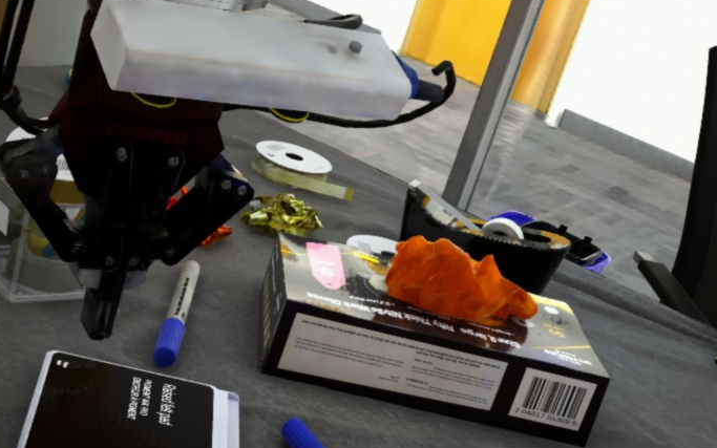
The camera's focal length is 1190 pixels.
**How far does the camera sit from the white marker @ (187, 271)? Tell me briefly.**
It's about 90 centimeters away.

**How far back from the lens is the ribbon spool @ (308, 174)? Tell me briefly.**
About 121 centimeters from the camera.

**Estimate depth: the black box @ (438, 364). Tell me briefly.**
It's roughly 83 centimeters from the lens.

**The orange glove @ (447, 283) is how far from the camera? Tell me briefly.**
Roughly 82 centimeters.

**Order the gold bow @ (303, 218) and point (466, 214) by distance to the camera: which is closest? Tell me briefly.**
That would be the gold bow @ (303, 218).

